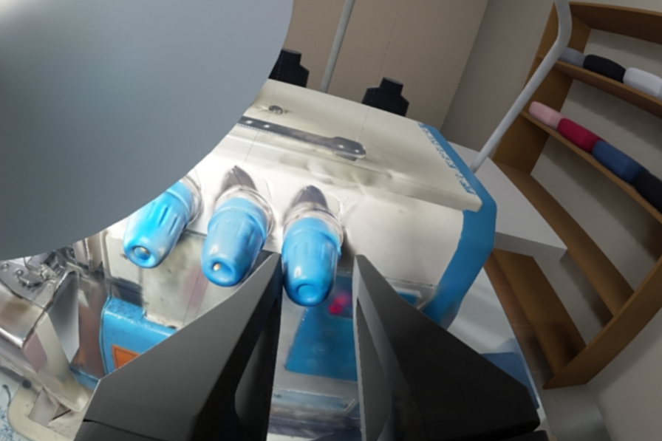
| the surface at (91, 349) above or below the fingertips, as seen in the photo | Below. |
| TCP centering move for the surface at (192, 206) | Left 4.9 cm, up 1.1 cm. |
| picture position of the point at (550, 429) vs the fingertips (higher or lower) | Lower. |
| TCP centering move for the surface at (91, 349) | Left 14.4 cm, down 9.3 cm. |
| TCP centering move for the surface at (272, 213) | Left 1.9 cm, up 0.3 cm. |
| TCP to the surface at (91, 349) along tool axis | 0.7 cm. |
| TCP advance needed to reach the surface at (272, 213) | 3.0 cm. |
